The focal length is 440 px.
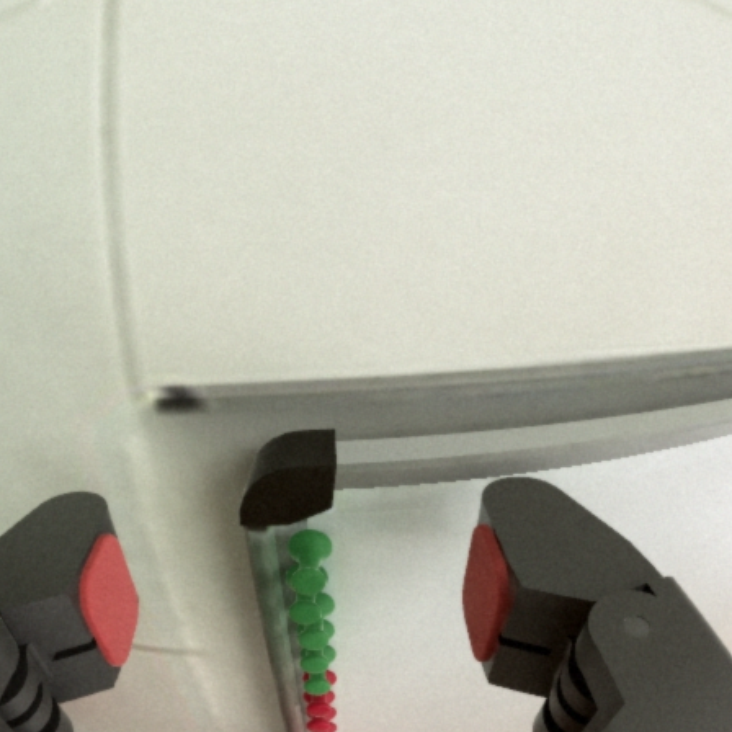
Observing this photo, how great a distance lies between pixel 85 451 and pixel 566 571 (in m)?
0.171

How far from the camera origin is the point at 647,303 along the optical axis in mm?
154

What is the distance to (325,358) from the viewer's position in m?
0.149

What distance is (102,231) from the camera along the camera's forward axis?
12.9 cm

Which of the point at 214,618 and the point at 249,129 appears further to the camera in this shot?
the point at 214,618

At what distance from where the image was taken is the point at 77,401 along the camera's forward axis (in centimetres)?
14.5

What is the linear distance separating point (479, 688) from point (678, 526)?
0.417ft

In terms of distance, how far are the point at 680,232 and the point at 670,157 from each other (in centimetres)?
3.1

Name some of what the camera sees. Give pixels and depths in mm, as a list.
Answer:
- green pin magnet (312, 549): 138 mm

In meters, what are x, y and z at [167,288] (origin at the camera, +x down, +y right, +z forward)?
(-0.026, -0.066, 0.137)

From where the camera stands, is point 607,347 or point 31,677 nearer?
point 31,677

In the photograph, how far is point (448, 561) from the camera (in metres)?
0.154

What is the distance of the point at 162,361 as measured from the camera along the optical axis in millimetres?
144

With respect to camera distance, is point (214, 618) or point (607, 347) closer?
point (607, 347)

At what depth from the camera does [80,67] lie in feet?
0.359

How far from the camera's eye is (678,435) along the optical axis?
0.468 ft

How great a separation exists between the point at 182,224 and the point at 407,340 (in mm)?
85

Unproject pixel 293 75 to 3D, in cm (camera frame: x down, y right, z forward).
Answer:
(-9.4, -2.1, 12.1)
